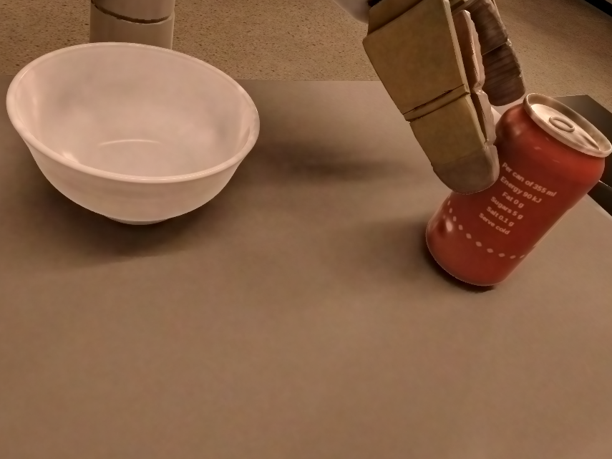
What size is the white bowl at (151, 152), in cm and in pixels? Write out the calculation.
Real size ~ 12.4 cm
Opposite edges: (13, 78), (234, 173)
Apparent size = sqrt((234 - 13)**2 + (173 - 78)**2) = 241 px
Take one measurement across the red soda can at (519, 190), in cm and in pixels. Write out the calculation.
Real size ~ 12.5 cm
Opposite edges: (458, 279), (575, 111)
Apparent size = sqrt((575 - 458)**2 + (279 - 111)**2) = 205 px
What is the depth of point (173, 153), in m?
0.324
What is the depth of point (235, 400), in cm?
23.1
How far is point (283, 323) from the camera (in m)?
0.269
